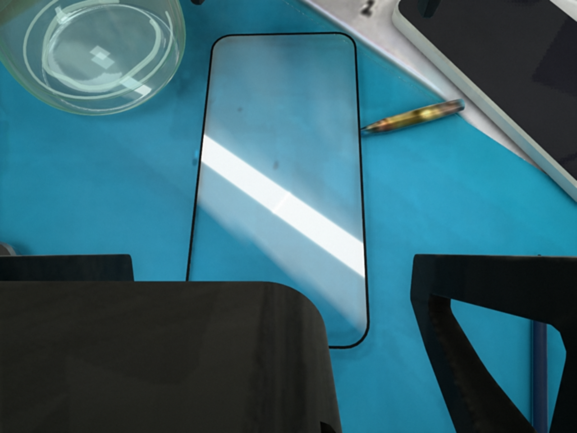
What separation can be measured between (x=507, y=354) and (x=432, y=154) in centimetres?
8.7

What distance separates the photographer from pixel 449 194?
17.6cm

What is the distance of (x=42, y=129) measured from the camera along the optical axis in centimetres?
18.5

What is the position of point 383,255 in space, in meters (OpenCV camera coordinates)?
(0.039, 0.016, 0.166)

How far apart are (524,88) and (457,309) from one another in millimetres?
107

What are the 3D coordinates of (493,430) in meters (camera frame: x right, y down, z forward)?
(0.040, 0.042, 0.080)

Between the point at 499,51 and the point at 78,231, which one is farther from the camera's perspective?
the point at 499,51

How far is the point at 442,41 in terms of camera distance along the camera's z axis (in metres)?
0.195

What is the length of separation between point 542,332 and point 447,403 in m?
0.083

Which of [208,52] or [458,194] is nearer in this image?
[458,194]

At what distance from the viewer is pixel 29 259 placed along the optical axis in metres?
0.072

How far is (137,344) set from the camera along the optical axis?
0.029m

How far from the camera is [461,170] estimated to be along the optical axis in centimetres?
18.0

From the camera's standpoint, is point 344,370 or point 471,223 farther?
point 471,223

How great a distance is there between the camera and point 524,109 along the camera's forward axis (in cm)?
18.1

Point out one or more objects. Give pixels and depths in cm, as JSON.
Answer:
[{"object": "dark blue thin pick", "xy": [537, 419], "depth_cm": 14.2}, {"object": "screen protector", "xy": [287, 214], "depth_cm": 16.7}]

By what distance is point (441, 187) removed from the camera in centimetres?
17.7

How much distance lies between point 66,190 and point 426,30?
0.598 feet
